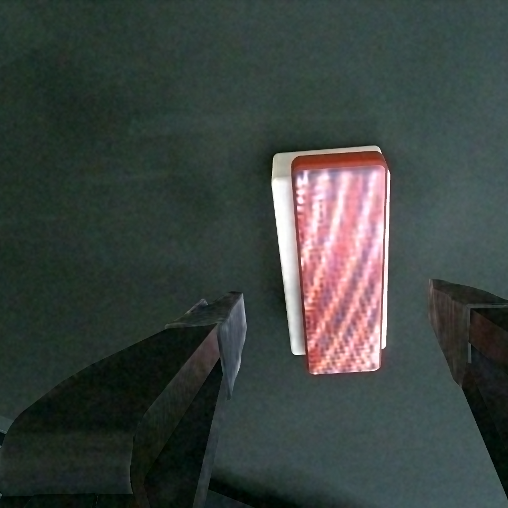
the red white block at (x=320, y=260) how wide
1) 3.4cm
2) 7.3cm
3) 1.6cm
1

Can you tell how far the red white block at (x=320, y=260) is from the camera?
1) 14.4cm
2) 8.6cm
1

